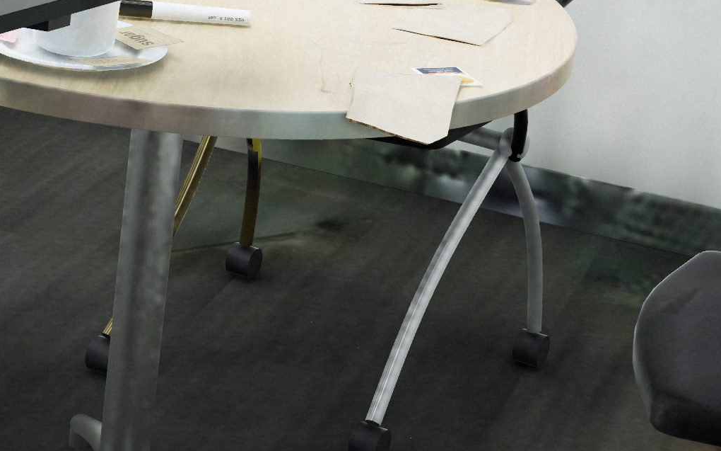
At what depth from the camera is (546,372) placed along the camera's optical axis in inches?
146.32

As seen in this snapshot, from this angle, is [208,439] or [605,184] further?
[605,184]

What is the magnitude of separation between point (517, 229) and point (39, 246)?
866 millimetres

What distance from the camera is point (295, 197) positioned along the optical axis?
4.310 m

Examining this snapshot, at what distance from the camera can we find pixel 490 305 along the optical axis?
394.7cm

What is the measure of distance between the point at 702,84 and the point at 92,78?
2004 mm

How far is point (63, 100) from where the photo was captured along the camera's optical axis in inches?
92.06

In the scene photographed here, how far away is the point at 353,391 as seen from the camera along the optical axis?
356.1 cm

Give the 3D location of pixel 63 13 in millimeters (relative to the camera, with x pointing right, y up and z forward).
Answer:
(-248, 176, 2059)

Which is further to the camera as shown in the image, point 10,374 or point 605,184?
point 605,184

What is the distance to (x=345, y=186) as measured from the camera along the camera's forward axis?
4401mm

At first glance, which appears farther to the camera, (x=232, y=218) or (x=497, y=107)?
(x=232, y=218)

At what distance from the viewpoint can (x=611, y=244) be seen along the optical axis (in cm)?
429.2

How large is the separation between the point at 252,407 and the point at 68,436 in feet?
0.955

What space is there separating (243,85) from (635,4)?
1879 mm

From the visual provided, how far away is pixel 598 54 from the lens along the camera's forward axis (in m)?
4.237

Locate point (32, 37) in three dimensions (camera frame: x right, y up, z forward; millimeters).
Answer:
(-329, 189, 2477)
